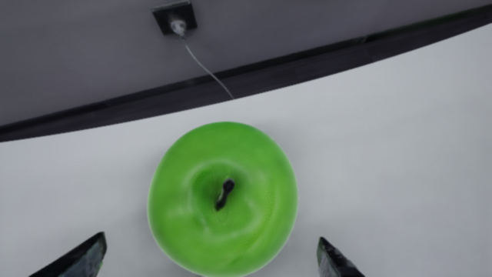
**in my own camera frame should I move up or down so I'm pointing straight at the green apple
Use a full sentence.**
To point right at the green apple, the image-frame shift for the gripper is up.

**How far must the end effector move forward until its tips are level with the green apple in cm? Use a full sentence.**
The fingertips would draw level with the green apple after a forward move of 0.7 cm.

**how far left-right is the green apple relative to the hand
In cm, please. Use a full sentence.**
Relative to the jaws, the side-to-side position of the green apple is 0.3 cm left.

